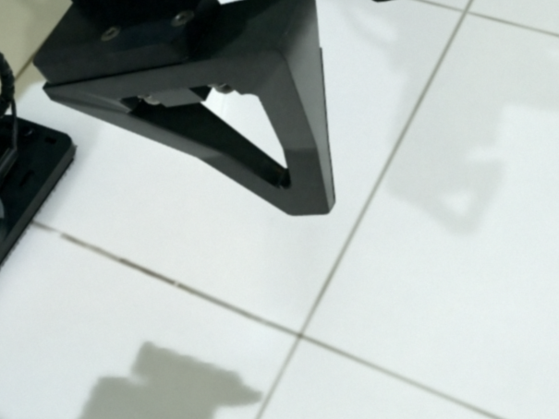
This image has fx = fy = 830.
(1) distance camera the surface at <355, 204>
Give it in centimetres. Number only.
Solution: 56.9
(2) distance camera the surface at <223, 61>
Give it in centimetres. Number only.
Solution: 17.2
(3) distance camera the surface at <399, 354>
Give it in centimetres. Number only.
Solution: 50.8
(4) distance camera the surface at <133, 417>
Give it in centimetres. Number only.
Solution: 50.7
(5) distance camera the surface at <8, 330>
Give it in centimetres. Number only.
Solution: 54.8
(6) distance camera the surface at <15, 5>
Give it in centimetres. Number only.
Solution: 71.5
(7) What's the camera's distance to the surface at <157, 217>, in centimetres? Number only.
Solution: 58.2
